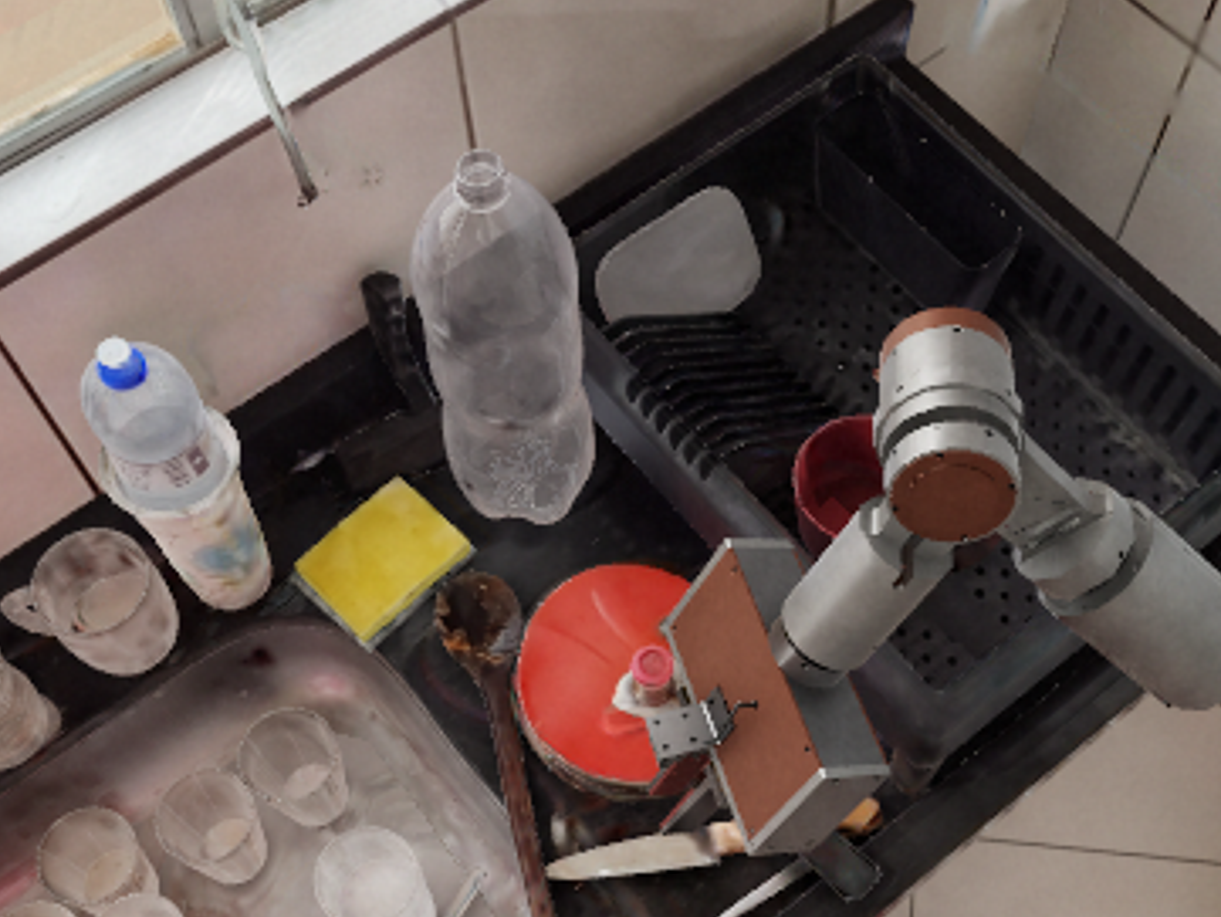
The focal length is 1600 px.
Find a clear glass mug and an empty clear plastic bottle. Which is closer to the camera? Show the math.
Clear glass mug: pixel (79, 600), depth ≈ 113.3 cm
Empty clear plastic bottle: pixel (522, 363), depth ≈ 98.0 cm
Depths: 98.0 < 113.3
Closer to the camera: empty clear plastic bottle
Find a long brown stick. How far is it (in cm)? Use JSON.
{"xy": [498, 631], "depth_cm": 115.8}
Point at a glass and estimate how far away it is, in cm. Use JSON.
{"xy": [373, 861], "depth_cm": 115.7}
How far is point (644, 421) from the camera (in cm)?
112.0
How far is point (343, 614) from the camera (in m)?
1.150
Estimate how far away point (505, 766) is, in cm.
110.1
